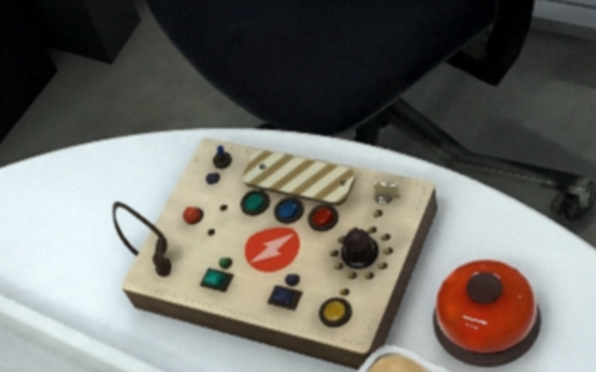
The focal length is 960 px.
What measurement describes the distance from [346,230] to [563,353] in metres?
0.171

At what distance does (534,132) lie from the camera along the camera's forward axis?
1666mm

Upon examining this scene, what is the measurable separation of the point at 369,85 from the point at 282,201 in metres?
0.473

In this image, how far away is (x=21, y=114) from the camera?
1943mm

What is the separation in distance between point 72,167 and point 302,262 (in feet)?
0.823

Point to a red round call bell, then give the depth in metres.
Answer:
(500, 310), 0.610 metres

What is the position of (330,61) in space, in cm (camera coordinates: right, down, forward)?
(4.0, -15.0, 117.6)

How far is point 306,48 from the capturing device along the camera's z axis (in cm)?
120.4

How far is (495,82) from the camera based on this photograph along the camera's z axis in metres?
1.232

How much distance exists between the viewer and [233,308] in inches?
26.07

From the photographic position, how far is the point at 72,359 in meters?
0.684

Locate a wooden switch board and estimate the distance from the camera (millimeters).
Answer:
(321, 233), 687 millimeters

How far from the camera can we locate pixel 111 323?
709 mm

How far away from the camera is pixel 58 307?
0.728 meters

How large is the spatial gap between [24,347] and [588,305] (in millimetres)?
407

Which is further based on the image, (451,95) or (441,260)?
(451,95)

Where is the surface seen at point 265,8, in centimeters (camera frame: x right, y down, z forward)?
(-4.4, -23.2, 128.0)
